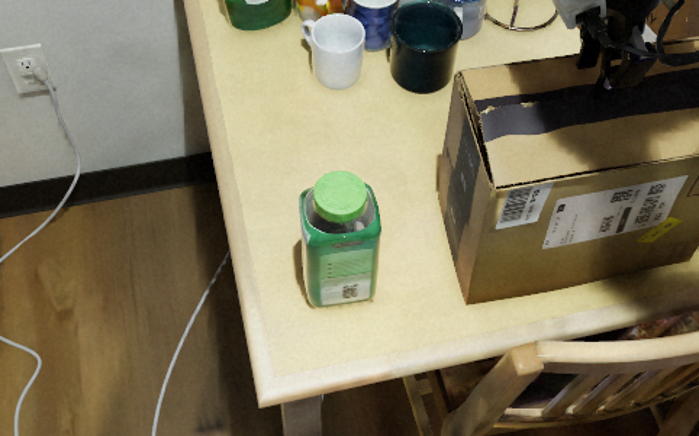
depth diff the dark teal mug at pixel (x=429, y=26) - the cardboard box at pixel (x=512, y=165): 0.39 meters
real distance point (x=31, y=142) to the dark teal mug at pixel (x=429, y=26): 1.03 meters
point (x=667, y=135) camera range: 0.93 meters
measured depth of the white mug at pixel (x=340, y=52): 1.22 meters
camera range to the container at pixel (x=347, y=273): 1.02 meters
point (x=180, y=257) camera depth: 2.03 meters
